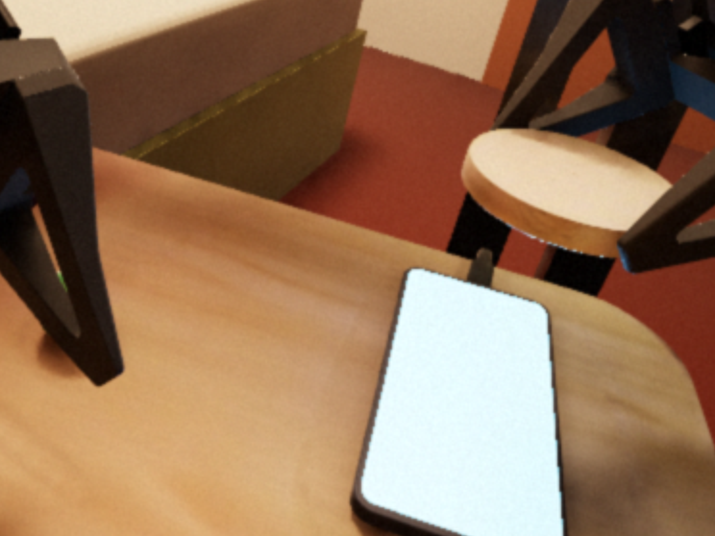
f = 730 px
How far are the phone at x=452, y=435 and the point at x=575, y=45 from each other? 149mm
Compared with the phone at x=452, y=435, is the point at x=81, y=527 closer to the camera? Yes
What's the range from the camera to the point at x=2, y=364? 269mm
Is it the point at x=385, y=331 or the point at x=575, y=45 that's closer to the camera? The point at x=575, y=45
